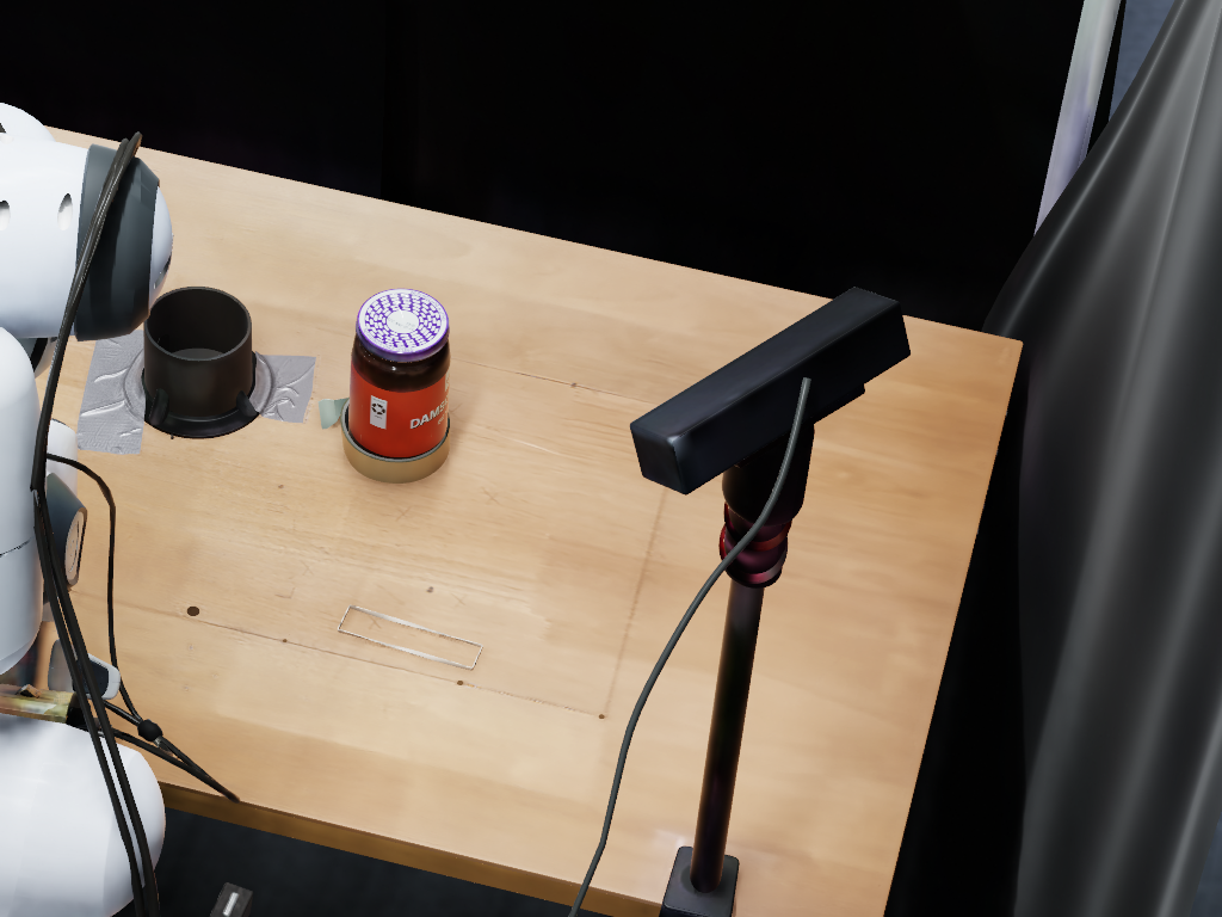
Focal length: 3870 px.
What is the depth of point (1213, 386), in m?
2.348
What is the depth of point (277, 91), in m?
3.289
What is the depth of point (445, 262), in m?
2.987
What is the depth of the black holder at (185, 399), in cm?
288.4
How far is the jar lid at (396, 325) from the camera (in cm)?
274.6
